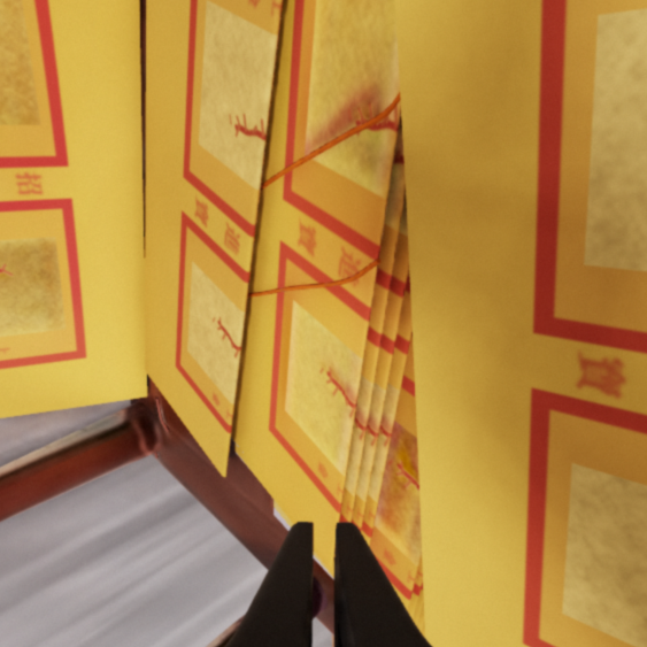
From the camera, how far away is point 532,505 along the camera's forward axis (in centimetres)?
23.3

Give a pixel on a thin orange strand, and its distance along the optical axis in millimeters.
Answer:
[263,293], 327 millimeters

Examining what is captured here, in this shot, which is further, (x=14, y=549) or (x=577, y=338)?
(x=14, y=549)

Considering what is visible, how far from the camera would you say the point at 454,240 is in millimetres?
217

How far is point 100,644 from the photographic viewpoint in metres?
0.662

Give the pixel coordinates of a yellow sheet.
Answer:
(187, 261)

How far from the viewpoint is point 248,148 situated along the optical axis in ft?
0.961

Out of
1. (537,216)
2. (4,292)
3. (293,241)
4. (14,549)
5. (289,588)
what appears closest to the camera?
(289,588)

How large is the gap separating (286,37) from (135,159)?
0.173 meters

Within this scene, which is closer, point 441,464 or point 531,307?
point 531,307

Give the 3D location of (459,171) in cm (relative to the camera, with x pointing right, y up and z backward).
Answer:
(4.4, 4.9, -20.8)

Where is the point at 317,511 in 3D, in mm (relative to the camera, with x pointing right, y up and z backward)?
(-3, -100, -333)

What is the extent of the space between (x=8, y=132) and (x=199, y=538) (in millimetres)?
506

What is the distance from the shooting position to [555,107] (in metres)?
0.181

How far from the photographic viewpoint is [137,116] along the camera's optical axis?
15.27 inches

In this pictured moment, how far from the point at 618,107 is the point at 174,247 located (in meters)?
0.274

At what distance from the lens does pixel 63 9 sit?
343 mm

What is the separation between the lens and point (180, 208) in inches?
14.35

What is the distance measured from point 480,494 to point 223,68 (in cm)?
21.8
